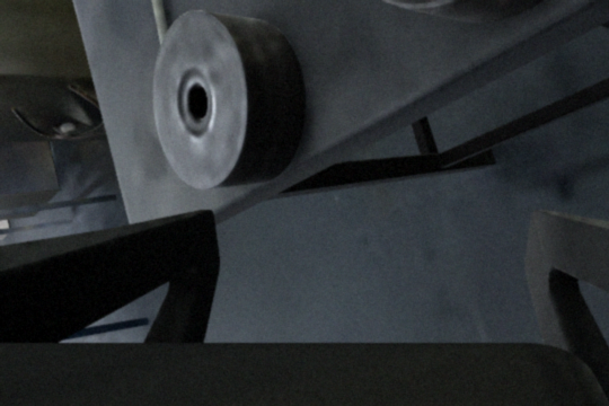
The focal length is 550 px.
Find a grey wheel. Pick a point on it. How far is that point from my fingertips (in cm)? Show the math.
Where the fingertips would meet: at (372, 237), depth: about 11.9 cm
Grey wheel: at (256, 106), depth: about 27.7 cm
Ahead = object depth - fingertip depth = 27.7 - 11.9 = 15.8 cm
Right of the fingertips: about -5.5 cm
Down from the fingertips: about -5.6 cm
Distance = sqrt(ahead^2 + right^2 + down^2) = sqrt(15.8^2 + (-5.5)^2 + (-5.6)^2) = 17.6 cm
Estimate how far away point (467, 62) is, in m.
0.23
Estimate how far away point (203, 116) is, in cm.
31.4
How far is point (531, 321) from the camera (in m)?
0.83
